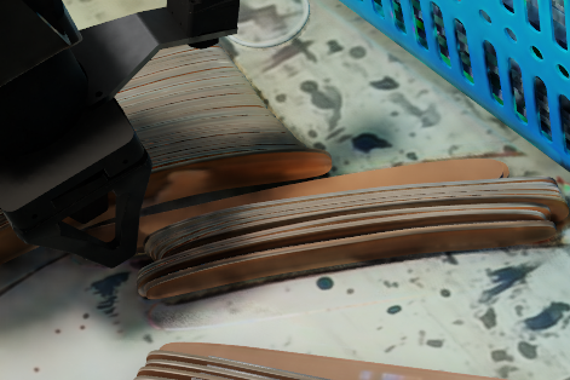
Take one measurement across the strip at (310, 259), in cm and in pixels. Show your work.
Actual span ≈ 19.4 cm
Opposite edges: (147, 284), (554, 223)
Apparent span = √((554 − 147)² + (284 − 223)²) = 412 px
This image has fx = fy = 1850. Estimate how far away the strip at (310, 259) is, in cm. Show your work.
Depth = focal length × actual span ÷ apparent span = 1850 × 19.4 ÷ 412 = 87.1 cm
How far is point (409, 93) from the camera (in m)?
0.97
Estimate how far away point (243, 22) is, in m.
1.01
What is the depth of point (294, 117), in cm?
95.9
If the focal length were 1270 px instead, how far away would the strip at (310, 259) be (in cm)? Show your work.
Depth = focal length × actual span ÷ apparent span = 1270 × 19.4 ÷ 412 = 59.8 cm
